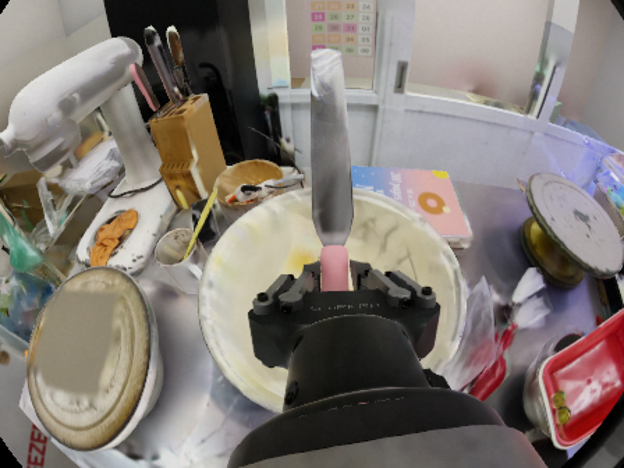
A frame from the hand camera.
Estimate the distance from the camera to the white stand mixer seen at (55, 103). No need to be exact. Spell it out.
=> twenty-four centimetres
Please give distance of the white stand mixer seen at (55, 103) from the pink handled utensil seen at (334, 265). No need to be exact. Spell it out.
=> forty-nine centimetres
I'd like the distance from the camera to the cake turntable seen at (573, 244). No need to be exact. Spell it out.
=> thirty-one centimetres
